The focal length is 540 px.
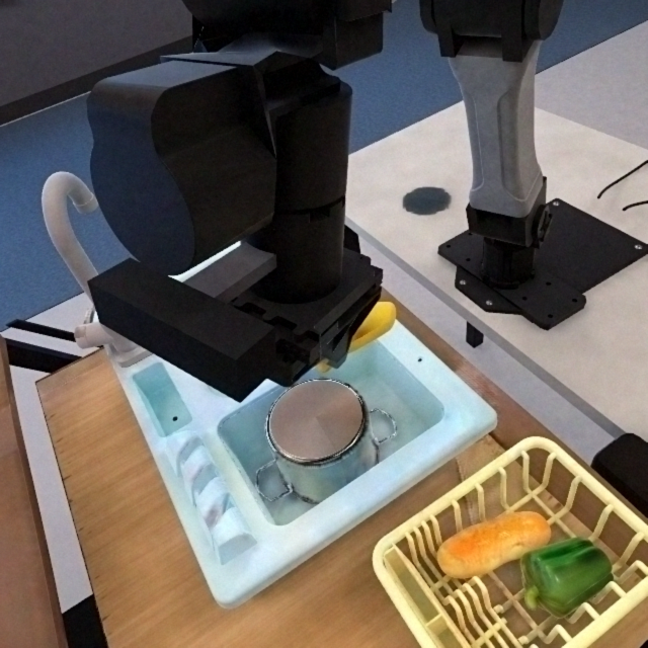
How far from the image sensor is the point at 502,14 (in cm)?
38.1

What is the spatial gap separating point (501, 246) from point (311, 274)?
1.422ft

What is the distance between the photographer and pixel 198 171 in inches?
7.48

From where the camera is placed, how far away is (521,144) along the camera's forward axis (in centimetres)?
50.2

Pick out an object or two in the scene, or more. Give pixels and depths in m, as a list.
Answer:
- silver metal pot (299, 431): 0.445 m
- grey toy faucet spout (56, 180): 0.465 m
- green bell pepper (566, 576): 0.379 m
- orange brown hot dog bun (511, 538): 0.423 m
- yellow dish rack (432, 624): 0.373 m

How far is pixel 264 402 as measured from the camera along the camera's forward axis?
0.50 meters

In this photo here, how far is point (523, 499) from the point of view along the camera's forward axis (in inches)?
18.41

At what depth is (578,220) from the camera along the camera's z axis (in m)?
0.75

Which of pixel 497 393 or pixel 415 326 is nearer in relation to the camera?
pixel 497 393

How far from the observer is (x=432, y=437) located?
1.433ft

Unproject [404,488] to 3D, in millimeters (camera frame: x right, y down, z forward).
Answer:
(62, 127, 418)

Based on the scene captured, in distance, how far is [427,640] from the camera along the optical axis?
363mm

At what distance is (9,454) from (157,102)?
448 mm

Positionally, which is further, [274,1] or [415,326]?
[415,326]

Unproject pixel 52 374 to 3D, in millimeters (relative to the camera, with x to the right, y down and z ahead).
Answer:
(-349, 64, 696)

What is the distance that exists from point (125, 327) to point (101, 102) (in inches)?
4.05

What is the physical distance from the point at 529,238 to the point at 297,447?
1.178ft

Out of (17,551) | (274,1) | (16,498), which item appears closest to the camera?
(274,1)
